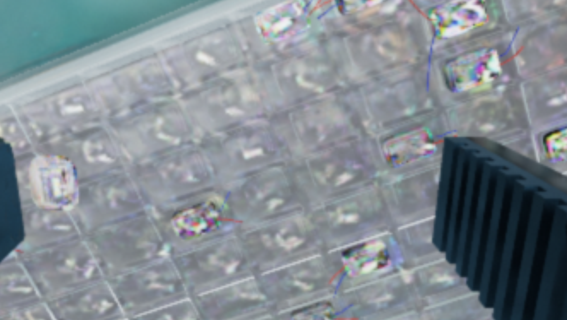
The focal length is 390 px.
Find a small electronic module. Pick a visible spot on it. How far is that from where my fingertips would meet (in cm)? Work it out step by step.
Where the fingertips would meet: pixel (230, 192), depth ~ 8.1 cm
Small electronic module: pixel (60, 171), depth ~ 17.9 cm
Forward = object depth - fingertip depth = 17.9 - 8.1 = 9.8 cm
Right of the fingertips ~ -8.5 cm
Down from the fingertips ~ 1.1 cm
Total distance = sqrt(forward**2 + right**2 + down**2) = sqrt(9.8**2 + (-8.5)**2 + 1.1**2) = 13.0 cm
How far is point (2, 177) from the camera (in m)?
0.076
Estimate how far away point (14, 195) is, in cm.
8.0
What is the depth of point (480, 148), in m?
0.072
